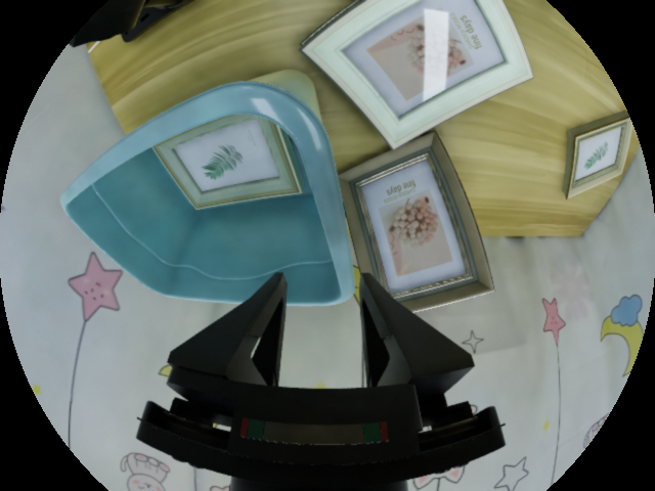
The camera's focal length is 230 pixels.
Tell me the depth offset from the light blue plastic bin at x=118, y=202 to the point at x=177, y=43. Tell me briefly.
Just about -6.8 centimetres.
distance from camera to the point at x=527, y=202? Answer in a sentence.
Its depth is about 29.5 centimetres.
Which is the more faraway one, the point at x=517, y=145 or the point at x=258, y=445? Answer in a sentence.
That's the point at x=517, y=145.
